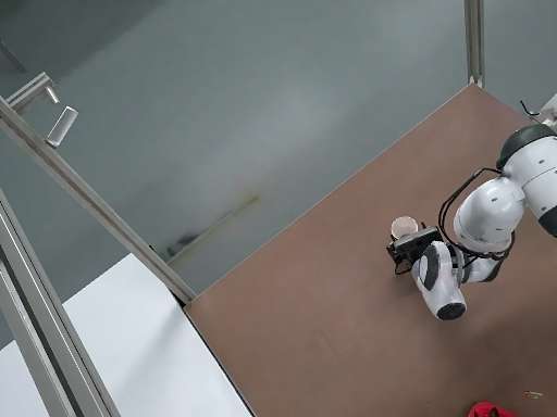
Q1. Estimate depth: the point at 521,174.
(A) 0.6 m
(B) 1.2 m
A1. B

Q2. Please estimate how far the point at 521,174 lies from the point at 531,236.
(A) 1.2 m
(B) 0.4 m
(C) 0.2 m
(D) 0.6 m
A2. D

Q3. So how far away from us is the point at 333,255 in this picture?
(A) 1.0 m
(B) 3.7 m
(C) 1.9 m
A3. C

